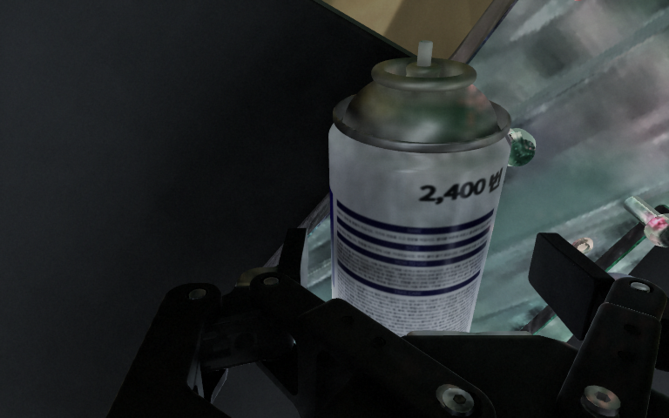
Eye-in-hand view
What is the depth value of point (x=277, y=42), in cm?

Approx. 17.4 centimeters

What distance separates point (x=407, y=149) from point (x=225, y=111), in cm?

Approx. 10.8 centimeters

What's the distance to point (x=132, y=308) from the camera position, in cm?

Approx. 25.5 centimeters

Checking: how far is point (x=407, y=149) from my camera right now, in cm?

Approx. 11.3 centimeters

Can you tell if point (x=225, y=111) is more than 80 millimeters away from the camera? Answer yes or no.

Yes

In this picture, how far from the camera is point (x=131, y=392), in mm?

Approx. 74 millimeters

